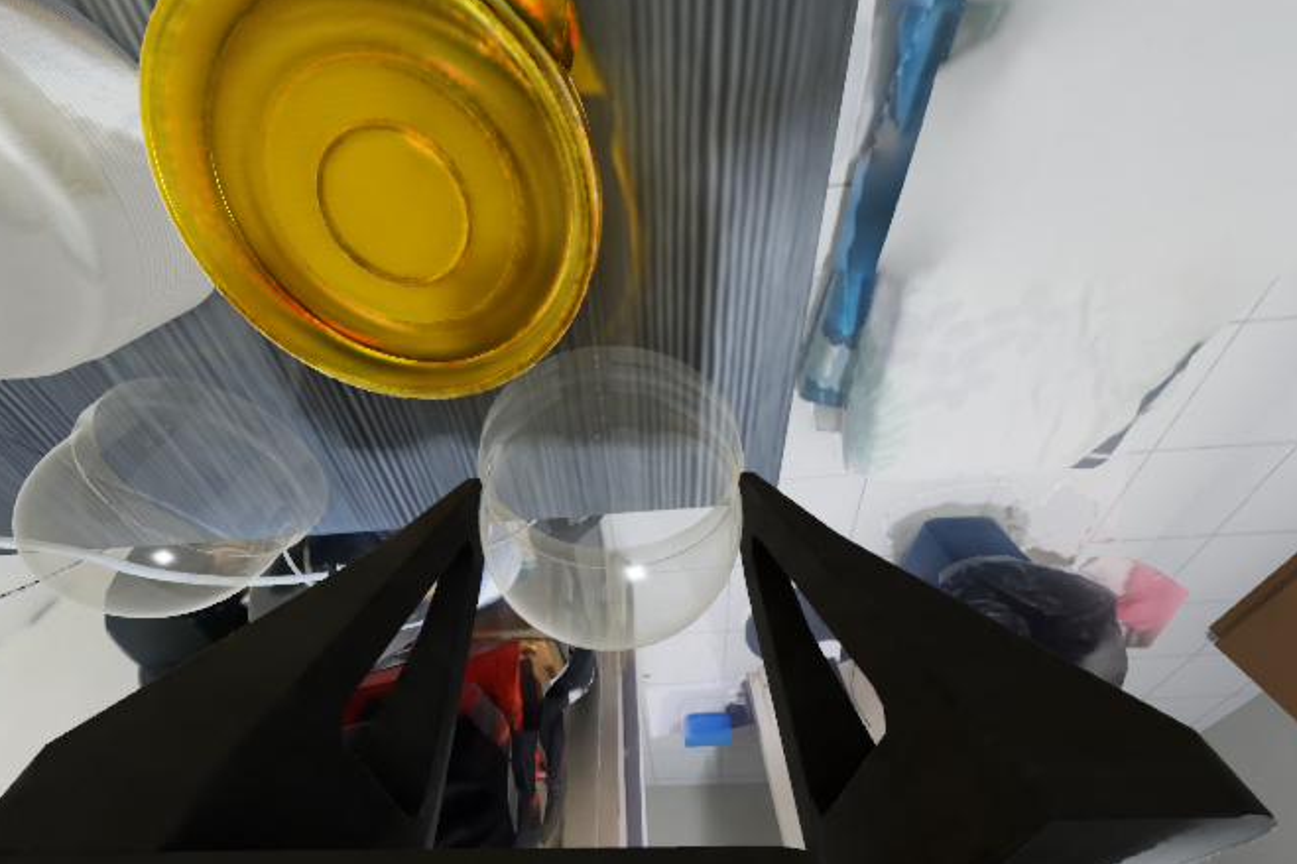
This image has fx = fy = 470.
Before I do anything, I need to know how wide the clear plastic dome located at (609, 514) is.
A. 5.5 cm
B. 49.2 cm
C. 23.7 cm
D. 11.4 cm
A
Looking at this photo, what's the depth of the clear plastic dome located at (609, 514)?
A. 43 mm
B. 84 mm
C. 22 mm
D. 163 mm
B
